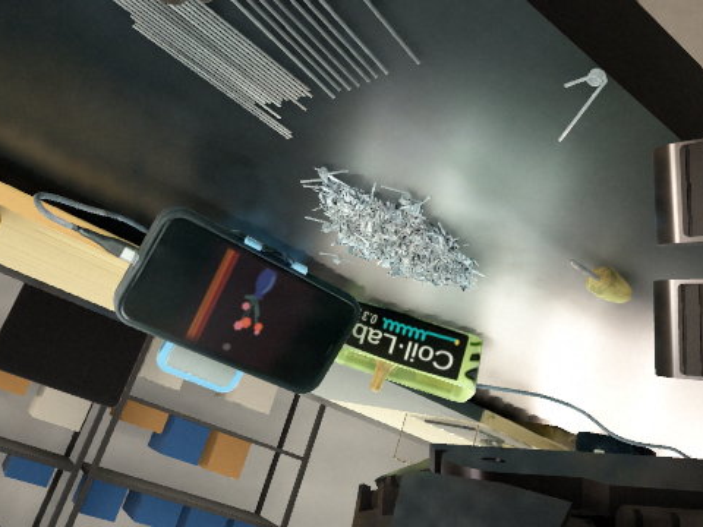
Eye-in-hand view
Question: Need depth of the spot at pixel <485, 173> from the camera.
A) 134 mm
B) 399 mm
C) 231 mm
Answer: C) 231 mm

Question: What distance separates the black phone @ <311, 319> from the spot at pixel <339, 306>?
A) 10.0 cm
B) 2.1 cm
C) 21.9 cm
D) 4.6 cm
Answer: B) 2.1 cm

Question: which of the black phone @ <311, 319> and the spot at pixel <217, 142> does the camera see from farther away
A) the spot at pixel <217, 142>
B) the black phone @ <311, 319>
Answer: B) the black phone @ <311, 319>

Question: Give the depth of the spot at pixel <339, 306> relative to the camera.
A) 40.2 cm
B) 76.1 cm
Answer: A) 40.2 cm

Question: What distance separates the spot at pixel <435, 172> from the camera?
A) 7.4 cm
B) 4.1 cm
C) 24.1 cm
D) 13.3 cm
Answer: C) 24.1 cm

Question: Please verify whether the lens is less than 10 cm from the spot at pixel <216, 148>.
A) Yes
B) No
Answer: B) No

